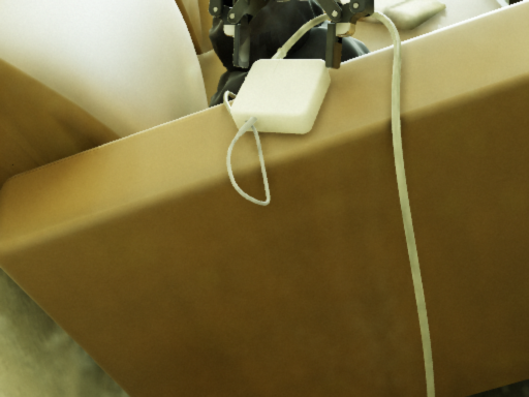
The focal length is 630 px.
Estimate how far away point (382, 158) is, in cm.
55.9
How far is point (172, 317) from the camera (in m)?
0.679
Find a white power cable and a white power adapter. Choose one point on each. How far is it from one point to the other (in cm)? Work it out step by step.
White power cable: pixel (427, 362), depth ≈ 55.5 cm
White power adapter: pixel (281, 92), depth ≈ 55.6 cm
Offset across the image ≈ 27.1 cm
Depth offset = 55.6 − 55.5 = 0.1 cm
Total distance = √(offset across the image² + depth offset²) = √(27.1² + 0.1²) = 27.1 cm
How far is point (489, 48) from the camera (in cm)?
55.3
